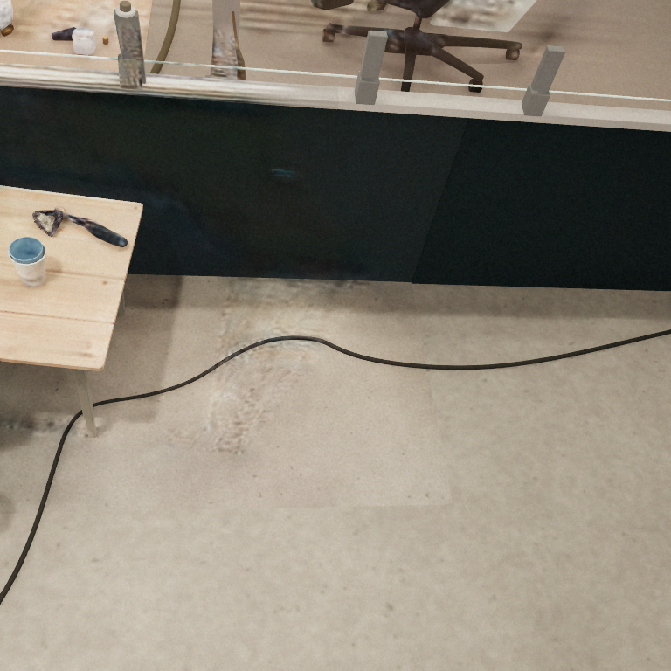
dist the white cup near column 27, row 272 to the blue cup near column 30, row 252, in m? Return JSON.
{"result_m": 0.07}
the depth at the blue cup near column 30, row 252, in m? Return JSON.
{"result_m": 2.10}
For this image, determine the depth of the white cup near column 27, row 272. In m, please. Return JSON.
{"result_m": 2.06}
For this image, determine the depth of the point at column 17, row 227. In m, please. Return JSON.
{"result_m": 2.24}
I need the actual distance from the point at column 125, row 222 to the point at column 36, row 253, not the on-screen one. In m, please. Return JSON.
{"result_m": 0.30}
What distance is the point at column 51, row 343 from the camera at, in m? Return JSON.
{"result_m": 2.03}
If I'm looking through this camera, how far away is the point at column 36, row 253, in m? Return JSON.
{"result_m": 2.10}
Compute the depth of the point at column 125, row 222 in camera coordinates. In m, please. Return JSON.
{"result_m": 2.31}
